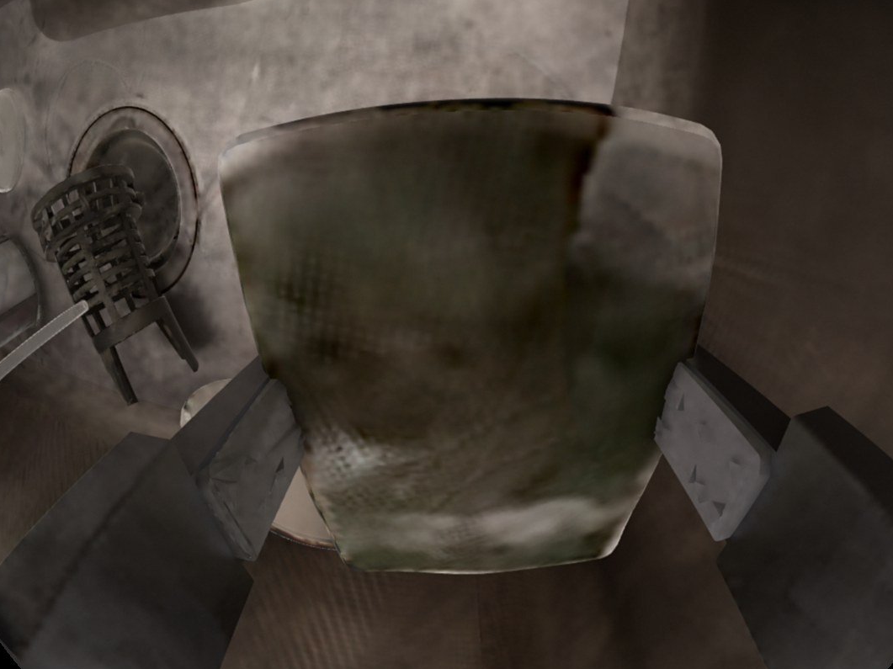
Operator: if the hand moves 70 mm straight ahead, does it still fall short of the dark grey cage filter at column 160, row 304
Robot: yes
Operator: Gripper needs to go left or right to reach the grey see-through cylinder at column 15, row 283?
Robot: left
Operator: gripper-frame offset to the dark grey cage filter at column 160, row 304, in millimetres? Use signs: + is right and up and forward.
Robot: (-161, -22, 93)
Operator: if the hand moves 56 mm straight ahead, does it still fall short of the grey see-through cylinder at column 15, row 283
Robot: yes
